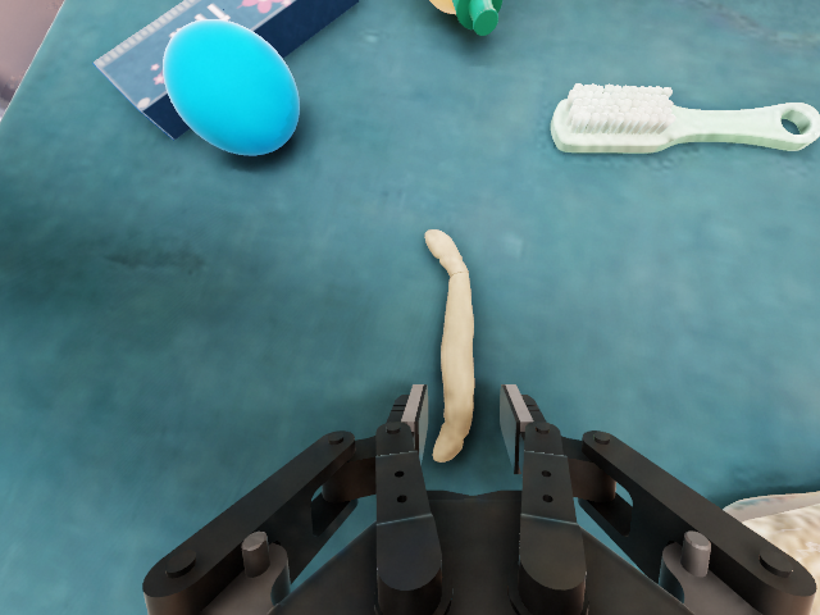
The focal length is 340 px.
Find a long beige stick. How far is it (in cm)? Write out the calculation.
Pixel: (451, 440)
Edges: (450, 459), (464, 271)
Size in pixels = √((464 - 450)² + (459 - 271)²) = 189 px
Actual size ≈ 9.8 cm
Depth = focal length × actual size / size in pixels = 340 × 9.8 / 189 = 17.6 cm
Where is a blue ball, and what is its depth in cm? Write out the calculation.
Pixel: (219, 95)
Edges: (190, 128), (271, 46)
Size in pixels = √((271 - 190)² + (128 - 46)²) = 115 px
Actual size ≈ 5.9 cm
Depth = focal length × actual size / size in pixels = 340 × 5.9 / 115 = 17.4 cm
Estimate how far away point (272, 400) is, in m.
0.18
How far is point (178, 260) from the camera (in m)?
0.20
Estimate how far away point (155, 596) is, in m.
0.06
